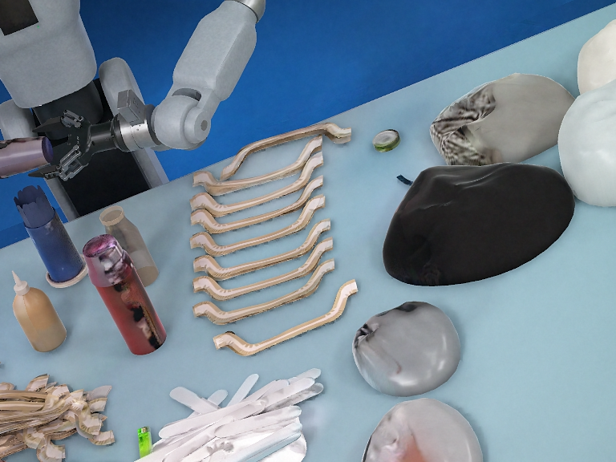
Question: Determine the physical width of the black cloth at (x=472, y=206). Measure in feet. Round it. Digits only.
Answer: 1

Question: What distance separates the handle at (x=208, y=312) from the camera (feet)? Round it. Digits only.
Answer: 14

